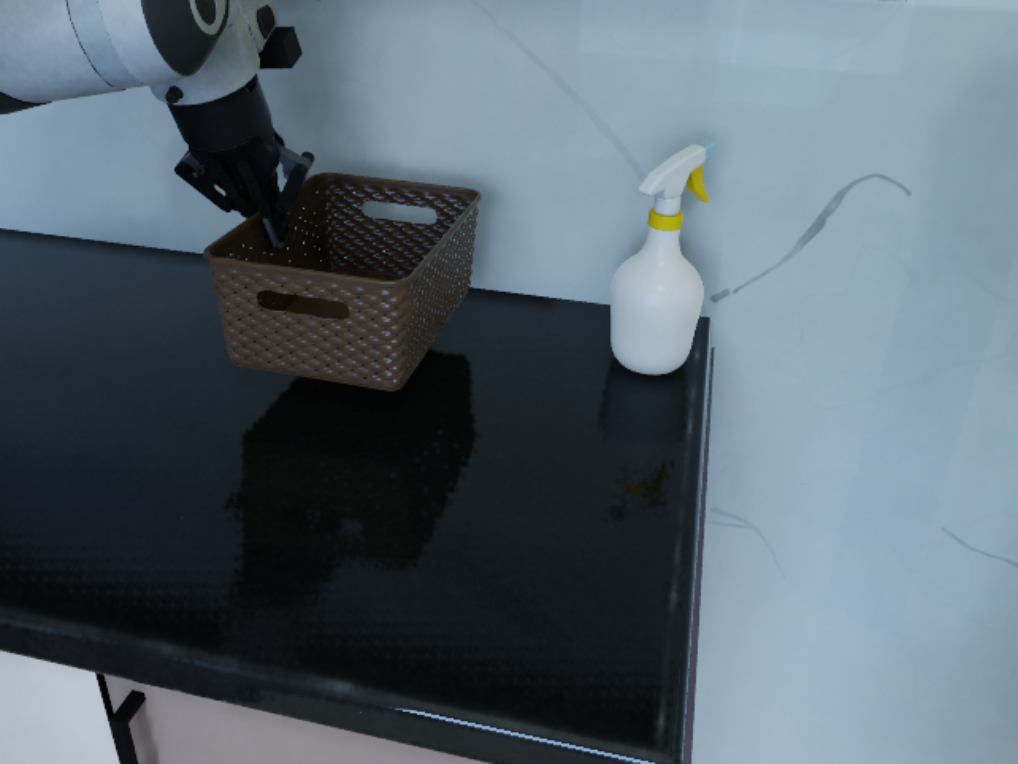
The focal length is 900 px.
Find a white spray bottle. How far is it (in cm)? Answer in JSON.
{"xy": [652, 313], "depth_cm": 81.5}
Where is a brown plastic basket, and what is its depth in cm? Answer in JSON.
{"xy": [354, 325], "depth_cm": 71.9}
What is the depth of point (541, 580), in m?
0.609
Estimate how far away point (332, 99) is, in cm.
96.2
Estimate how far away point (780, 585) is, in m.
1.111
